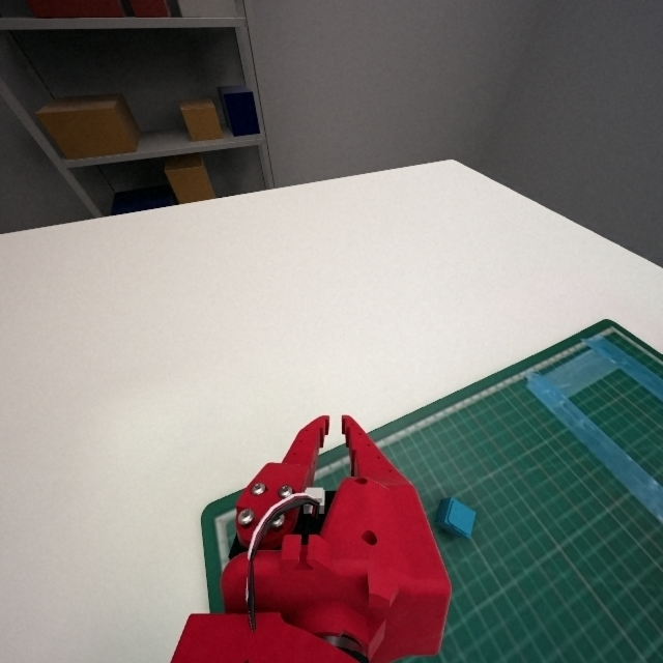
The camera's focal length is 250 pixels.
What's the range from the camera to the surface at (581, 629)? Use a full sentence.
The z-distance from the camera to the surface at (581, 629) is 5.6 inches.
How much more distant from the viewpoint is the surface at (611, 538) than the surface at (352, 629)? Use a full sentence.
From the viewpoint, the surface at (611, 538) is farther than the surface at (352, 629) by approximately 4.0 inches.
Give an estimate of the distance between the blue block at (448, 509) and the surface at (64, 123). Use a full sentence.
The direct distance between the blue block at (448, 509) and the surface at (64, 123) works out to 74.0 inches.
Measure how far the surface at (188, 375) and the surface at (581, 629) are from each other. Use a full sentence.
Between the surface at (188, 375) and the surface at (581, 629), the distance is 12.9 inches.
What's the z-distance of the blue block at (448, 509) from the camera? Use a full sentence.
From the lens, the blue block at (448, 509) is about 6.3 inches away.
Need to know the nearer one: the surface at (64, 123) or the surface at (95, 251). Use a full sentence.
The surface at (64, 123) and the surface at (95, 251) differ in depth, and the closer of them is the surface at (95, 251).
